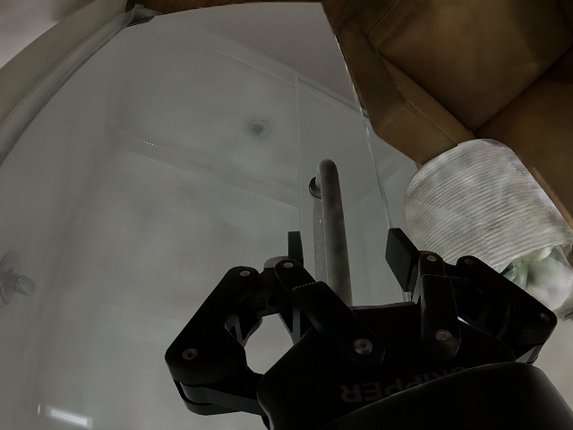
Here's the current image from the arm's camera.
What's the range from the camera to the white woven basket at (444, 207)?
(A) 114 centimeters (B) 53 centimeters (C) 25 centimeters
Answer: B
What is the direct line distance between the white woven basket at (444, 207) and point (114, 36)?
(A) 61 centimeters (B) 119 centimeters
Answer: B
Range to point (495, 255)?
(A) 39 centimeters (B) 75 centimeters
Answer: A
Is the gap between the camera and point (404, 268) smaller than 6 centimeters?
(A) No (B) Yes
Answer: A
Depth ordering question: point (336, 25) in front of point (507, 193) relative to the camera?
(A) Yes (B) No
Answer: B
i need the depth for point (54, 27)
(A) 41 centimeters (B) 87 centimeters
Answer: A
